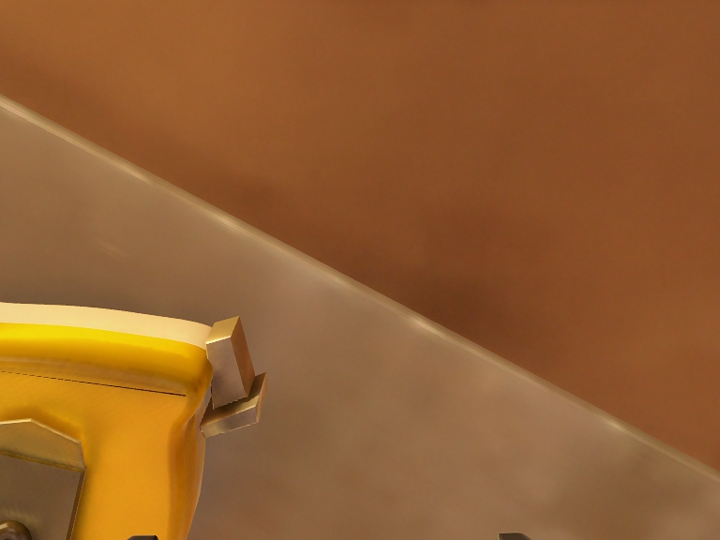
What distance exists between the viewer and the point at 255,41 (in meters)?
0.17

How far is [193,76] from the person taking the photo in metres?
0.17

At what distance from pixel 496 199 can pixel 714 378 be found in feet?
0.17

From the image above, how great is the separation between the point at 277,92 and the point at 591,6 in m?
0.05

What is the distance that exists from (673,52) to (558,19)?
0.02 meters

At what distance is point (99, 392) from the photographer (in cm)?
15.7

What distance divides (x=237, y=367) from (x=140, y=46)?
0.05 m

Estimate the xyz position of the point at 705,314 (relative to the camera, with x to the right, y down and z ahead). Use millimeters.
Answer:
(60, 8, 180)

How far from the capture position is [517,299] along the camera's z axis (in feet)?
0.59

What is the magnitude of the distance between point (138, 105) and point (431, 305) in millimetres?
60

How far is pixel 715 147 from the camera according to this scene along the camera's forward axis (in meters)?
0.17

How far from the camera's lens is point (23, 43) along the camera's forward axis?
0.17 m

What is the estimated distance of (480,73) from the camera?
0.554 feet

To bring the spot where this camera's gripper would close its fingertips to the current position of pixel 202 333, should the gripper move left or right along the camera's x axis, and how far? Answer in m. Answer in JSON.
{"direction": "left", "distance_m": 0.023}

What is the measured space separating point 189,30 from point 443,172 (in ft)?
0.16

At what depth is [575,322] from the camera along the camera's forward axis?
0.18m

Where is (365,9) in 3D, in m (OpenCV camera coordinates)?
(0.001, -0.042, 0.167)

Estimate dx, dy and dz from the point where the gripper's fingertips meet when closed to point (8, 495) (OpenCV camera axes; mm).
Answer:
(-50, 0, 45)

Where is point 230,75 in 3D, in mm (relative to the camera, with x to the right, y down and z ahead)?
(-21, -32, 171)

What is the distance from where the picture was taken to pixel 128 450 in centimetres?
15.9

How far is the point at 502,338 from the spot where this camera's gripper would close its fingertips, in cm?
7.7
